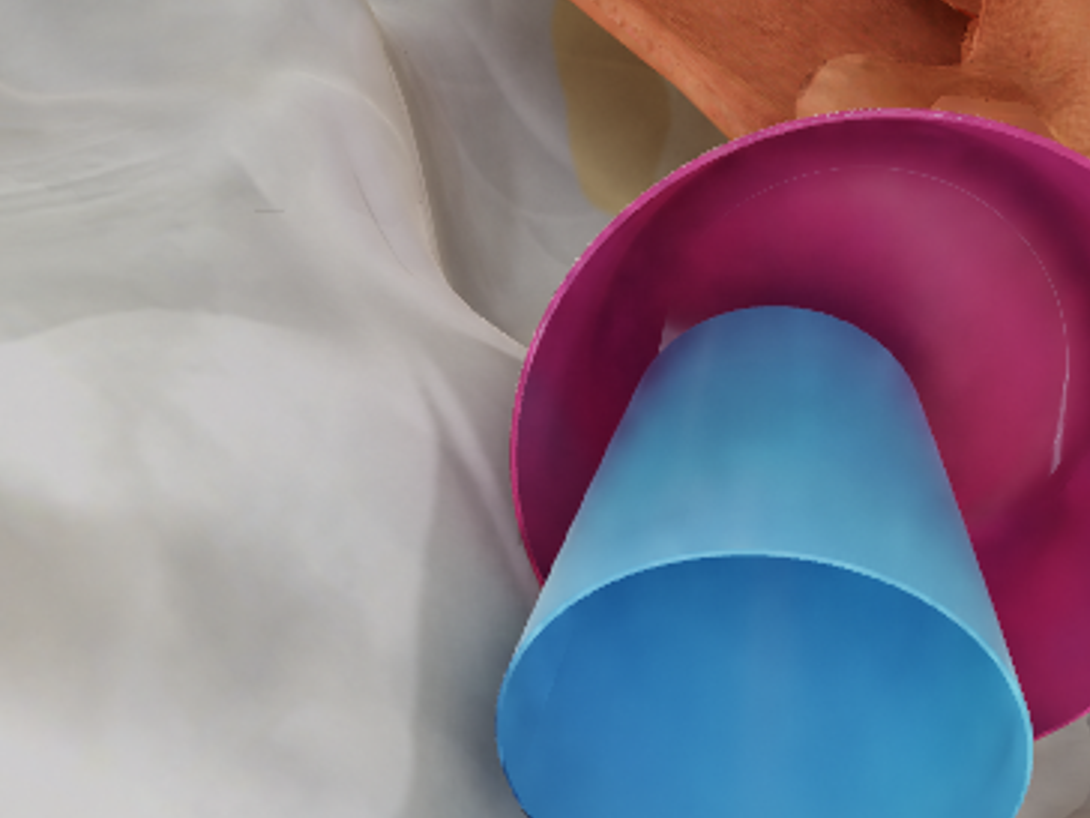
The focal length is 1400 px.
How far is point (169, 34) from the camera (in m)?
0.281
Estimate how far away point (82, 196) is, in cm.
24.6
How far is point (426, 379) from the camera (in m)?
0.256
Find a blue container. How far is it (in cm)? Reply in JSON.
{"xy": [774, 762], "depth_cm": 24.3}
